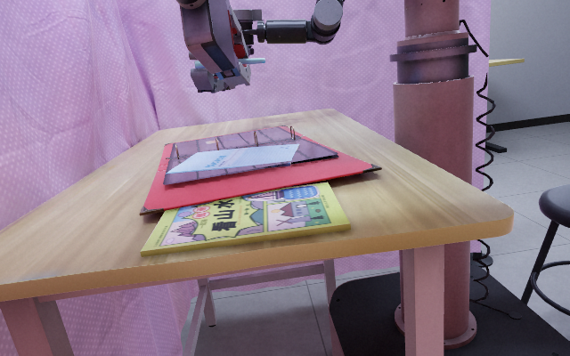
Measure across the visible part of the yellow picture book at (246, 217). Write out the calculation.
Real size ≈ 20.9 cm
Edge pixels: (153, 230), (340, 205)
Size in pixels = √((340 - 153)² + (230 - 205)²) = 189 px
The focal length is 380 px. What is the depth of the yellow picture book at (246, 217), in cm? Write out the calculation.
Depth = focal length × real size / size in pixels = 380 × 20.9 / 189 = 42.0 cm
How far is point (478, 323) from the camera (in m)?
0.93
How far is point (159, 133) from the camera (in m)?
1.21
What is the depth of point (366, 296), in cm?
109.0
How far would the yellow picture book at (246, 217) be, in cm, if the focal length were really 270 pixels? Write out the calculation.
Depth = focal length × real size / size in pixels = 270 × 20.9 / 189 = 29.9 cm
